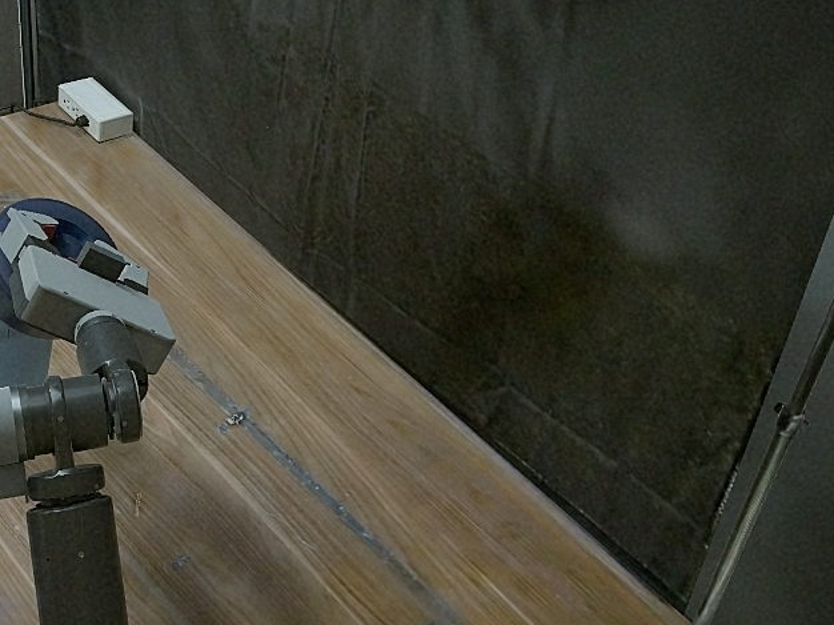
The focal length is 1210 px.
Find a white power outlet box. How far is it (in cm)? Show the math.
Position in the image: (79, 93)
Endpoints: (66, 83), (123, 135)
Span in the image = √((123 − 66)² + (135 − 83)²) = 77 px
True span ≈ 14.7 cm
Distance = focal length × true span / span in the image = 1210 × 14.7 / 77 = 231.0 cm
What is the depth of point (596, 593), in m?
1.590
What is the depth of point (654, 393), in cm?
155.8
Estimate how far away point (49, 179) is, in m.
2.054
